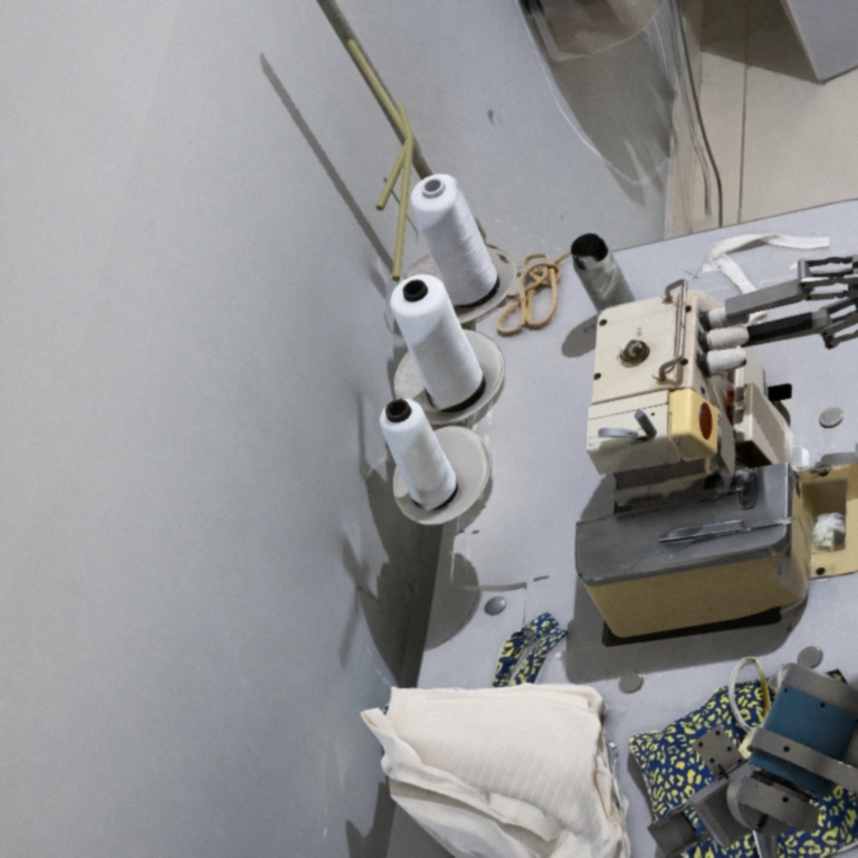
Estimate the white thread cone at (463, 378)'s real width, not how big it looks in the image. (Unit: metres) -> 0.06 meters.
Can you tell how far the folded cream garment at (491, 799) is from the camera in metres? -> 2.19 meters.
